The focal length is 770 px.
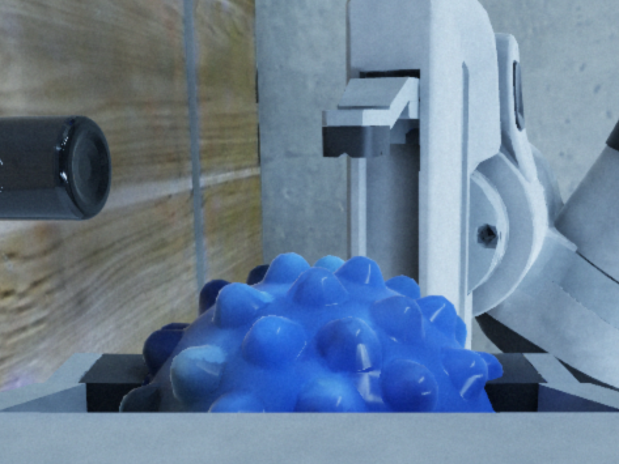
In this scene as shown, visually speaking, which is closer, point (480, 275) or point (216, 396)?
point (216, 396)

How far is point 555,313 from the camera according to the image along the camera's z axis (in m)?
0.388

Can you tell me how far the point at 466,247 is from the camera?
1.067ft

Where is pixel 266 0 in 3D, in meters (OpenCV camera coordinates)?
(-0.050, -0.268, 0.890)

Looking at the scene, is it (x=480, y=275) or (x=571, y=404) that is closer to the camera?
(x=571, y=404)

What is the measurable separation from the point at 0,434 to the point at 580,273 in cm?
34.9

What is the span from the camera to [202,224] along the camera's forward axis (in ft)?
2.334

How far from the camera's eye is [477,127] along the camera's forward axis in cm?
32.0

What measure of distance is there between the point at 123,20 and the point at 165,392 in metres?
0.487

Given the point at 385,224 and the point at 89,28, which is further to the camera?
the point at 89,28

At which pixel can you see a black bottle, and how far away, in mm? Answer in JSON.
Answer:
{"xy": [33, 184], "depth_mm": 318}

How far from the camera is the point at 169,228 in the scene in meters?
0.633

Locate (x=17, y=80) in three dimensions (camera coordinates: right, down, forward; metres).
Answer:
(-0.158, -0.082, 0.418)

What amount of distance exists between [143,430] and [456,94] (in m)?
0.239

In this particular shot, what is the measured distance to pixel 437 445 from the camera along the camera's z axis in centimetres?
7.0

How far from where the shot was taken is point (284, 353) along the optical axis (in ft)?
0.322

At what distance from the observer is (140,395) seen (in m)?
0.106

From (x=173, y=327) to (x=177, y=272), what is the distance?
0.536 m
